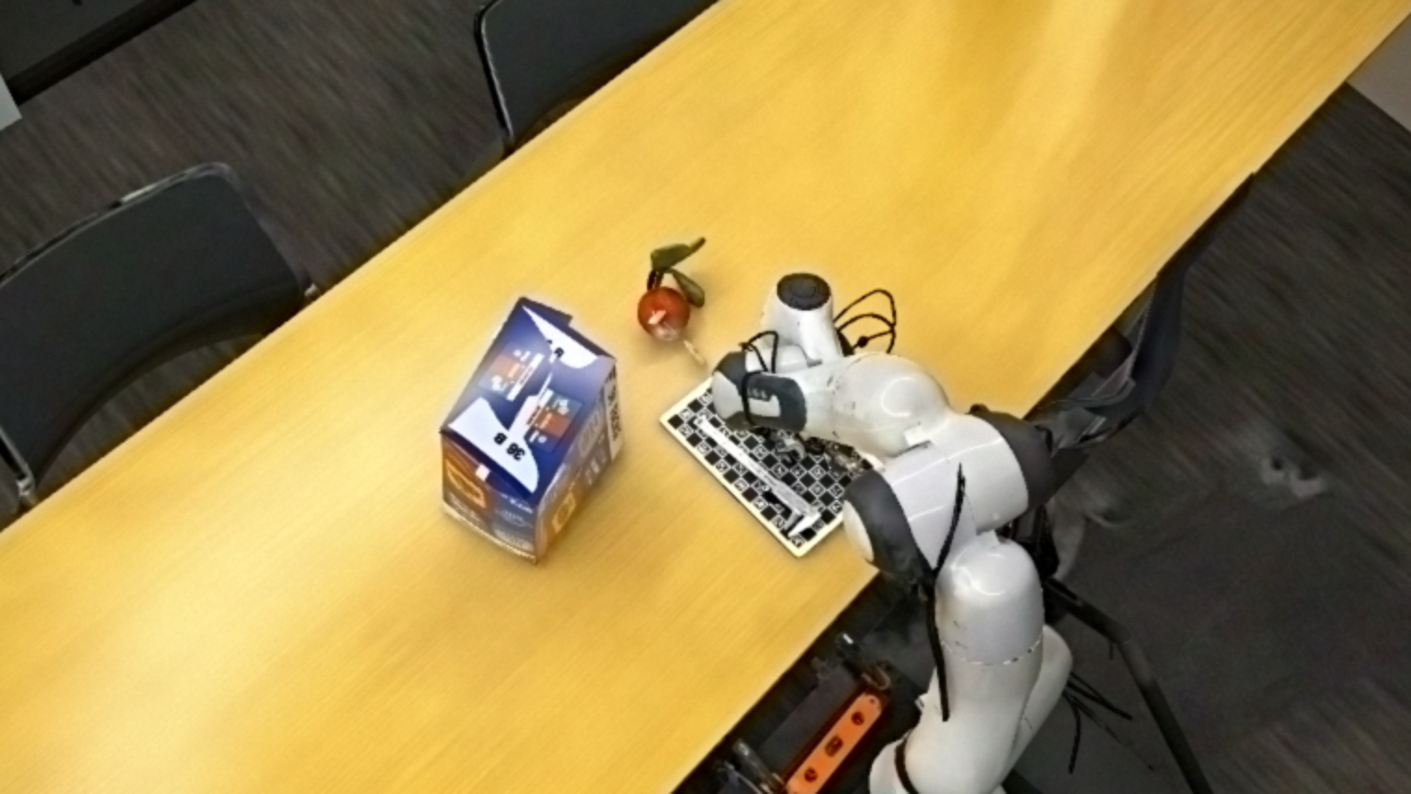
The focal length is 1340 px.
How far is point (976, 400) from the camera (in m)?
2.085
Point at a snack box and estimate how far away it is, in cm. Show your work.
Location: (543, 369)
Endpoints: (476, 529), (588, 338)
Size in pixels = √((588 − 476)² + (529 − 338)²) = 221 px
Actual size ≈ 30.5 cm
Depth = focal length × actual size ÷ size in pixels = 1340 × 30.5 ÷ 221 = 184.9 cm
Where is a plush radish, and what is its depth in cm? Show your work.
Location: (657, 311)
Endpoints: (669, 341), (672, 243)
Size in pixels = √((672 − 669)² + (341 − 243)²) = 98 px
Actual size ≈ 14.9 cm
Depth = focal length × actual size ÷ size in pixels = 1340 × 14.9 ÷ 98 = 203.7 cm
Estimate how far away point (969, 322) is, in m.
2.150
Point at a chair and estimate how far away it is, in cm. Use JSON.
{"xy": [199, 274], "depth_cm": 197.6}
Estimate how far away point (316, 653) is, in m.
1.802
